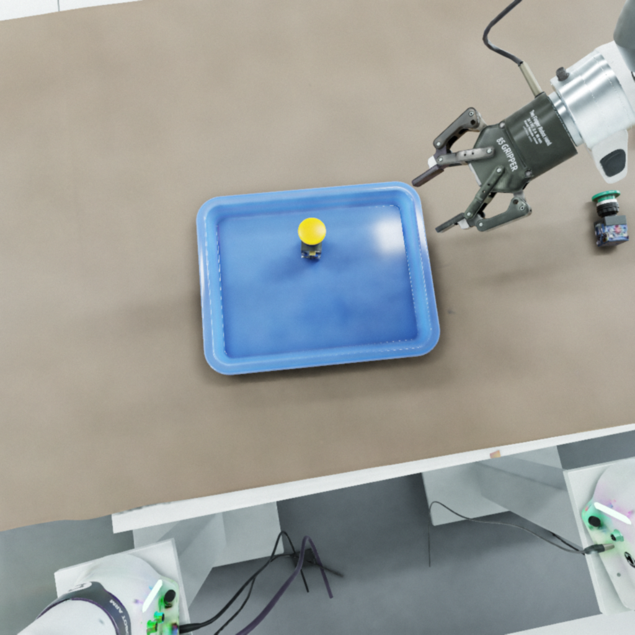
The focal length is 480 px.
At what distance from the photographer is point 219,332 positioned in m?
0.69

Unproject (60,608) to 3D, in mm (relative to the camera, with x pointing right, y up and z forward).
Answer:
(-307, -348, 578)

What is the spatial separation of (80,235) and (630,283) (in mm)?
835

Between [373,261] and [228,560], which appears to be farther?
[228,560]

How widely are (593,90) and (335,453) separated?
52.0 centimetres

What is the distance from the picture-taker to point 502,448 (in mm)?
686

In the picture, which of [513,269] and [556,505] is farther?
[556,505]

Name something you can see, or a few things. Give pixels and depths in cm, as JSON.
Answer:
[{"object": "blue tray", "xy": [346, 320], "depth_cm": 71.1}, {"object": "green button", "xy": [613, 229], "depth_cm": 71.7}, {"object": "yellow button", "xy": [309, 237], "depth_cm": 65.1}]

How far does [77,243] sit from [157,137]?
0.20 m

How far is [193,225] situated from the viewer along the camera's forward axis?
0.74 metres

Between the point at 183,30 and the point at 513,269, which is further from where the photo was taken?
the point at 183,30

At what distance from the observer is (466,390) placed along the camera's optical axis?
0.70 m

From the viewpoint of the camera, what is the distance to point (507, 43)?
2.644 feet

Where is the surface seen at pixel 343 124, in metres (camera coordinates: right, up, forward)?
(0.042, 0.307, 0.772)

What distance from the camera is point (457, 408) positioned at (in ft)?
2.27

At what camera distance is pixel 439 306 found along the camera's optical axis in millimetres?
720

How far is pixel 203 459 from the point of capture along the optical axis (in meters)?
0.67

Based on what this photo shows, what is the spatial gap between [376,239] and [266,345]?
232 mm
